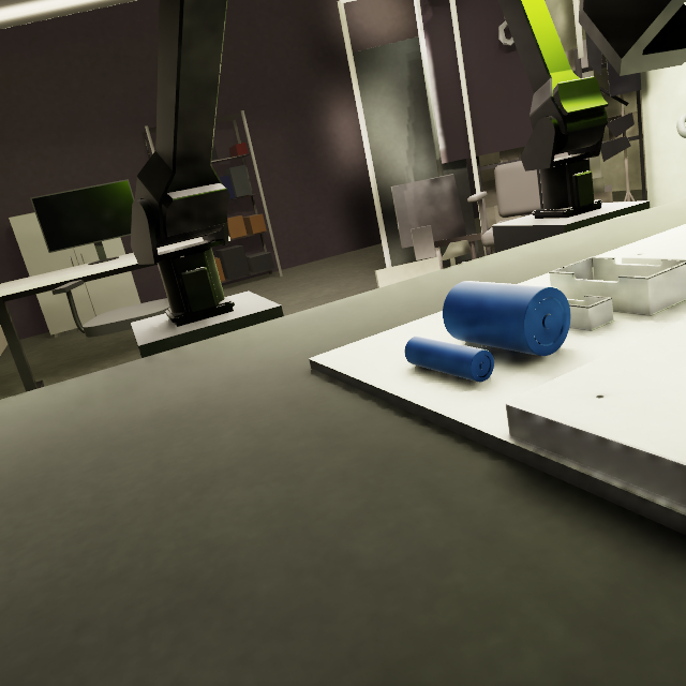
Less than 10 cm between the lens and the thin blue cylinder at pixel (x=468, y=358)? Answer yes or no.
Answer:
No
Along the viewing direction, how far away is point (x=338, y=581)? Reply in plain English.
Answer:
Point (x=338, y=581) has a depth from the camera of 16.6 cm.
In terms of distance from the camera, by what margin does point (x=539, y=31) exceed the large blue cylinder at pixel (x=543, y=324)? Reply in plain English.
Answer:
The extra depth of point (x=539, y=31) over the large blue cylinder at pixel (x=543, y=324) is 44.6 cm.
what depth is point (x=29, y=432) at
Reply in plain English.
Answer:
Along the camera's viewing axis, point (x=29, y=432) is 35.1 cm out.
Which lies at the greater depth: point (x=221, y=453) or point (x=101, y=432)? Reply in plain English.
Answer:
Checking point (x=221, y=453) against point (x=101, y=432), the farther from the camera turns out to be point (x=101, y=432).
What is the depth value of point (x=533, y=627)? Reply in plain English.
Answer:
Point (x=533, y=627) sits 13.6 cm from the camera.
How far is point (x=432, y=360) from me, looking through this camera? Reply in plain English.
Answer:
Point (x=432, y=360) appears at a camera distance of 28.3 cm.
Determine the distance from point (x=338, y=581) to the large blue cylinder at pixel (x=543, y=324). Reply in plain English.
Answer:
The direct distance between point (x=338, y=581) and the large blue cylinder at pixel (x=543, y=324) works out to 16.5 cm.
